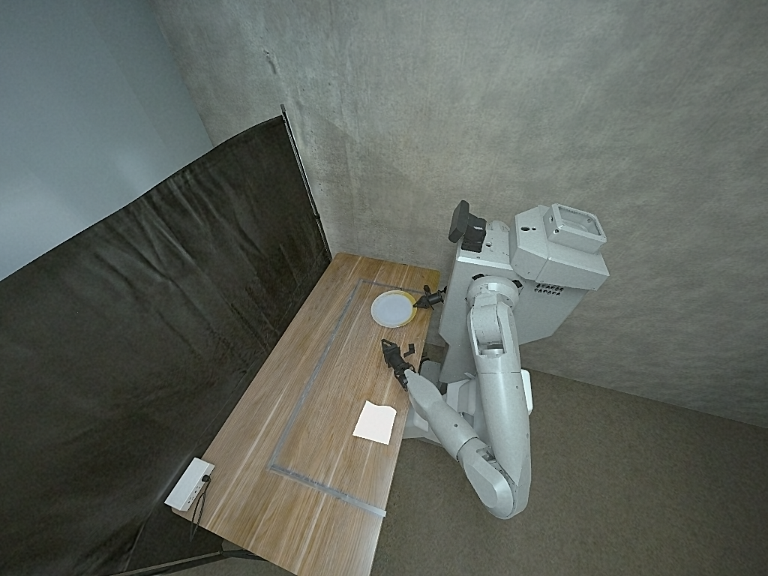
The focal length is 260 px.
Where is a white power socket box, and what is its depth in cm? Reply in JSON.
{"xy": [184, 497], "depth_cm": 90.4}
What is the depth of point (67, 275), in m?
0.560
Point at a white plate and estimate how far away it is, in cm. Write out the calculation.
Location: (391, 305)
Edges: (371, 309), (416, 309)
Span in pixels = 416 - 371 = 45 px
True span ≈ 25.9 cm
Depth = focal length * true span / span in pixels = 260 * 25.9 / 45 = 149.6 cm
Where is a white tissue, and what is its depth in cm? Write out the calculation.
Location: (379, 416)
Edges: (359, 417), (392, 426)
Span in pixels = sqrt((392 - 359)^2 + (426 - 417)^2) = 34 px
True span ≈ 14.2 cm
Depth = focal length * true span / span in pixels = 260 * 14.2 / 34 = 108.6 cm
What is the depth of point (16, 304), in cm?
49.6
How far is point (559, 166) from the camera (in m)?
1.121
